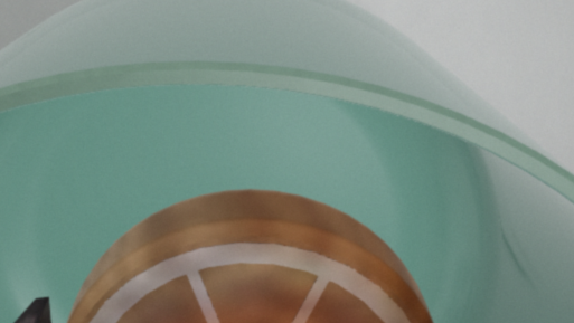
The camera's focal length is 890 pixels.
Which is the more faraway one, point 372,91 or point 279,313?
1) point 372,91
2) point 279,313
2)
Tell me how far into the scene point 402,300 sits, measured from the camera.
1) 47 millimetres
2) 75 millimetres
3) 119 millimetres
3)
If you measured from the camera, would point 38,86 or point 53,9 be closer?
1) point 53,9
2) point 38,86
2)
How far away does point 283,260 sit from the point where this was shot?
1) 212 millimetres
2) 116 millimetres
3) 34 millimetres
4) 63 millimetres
2)
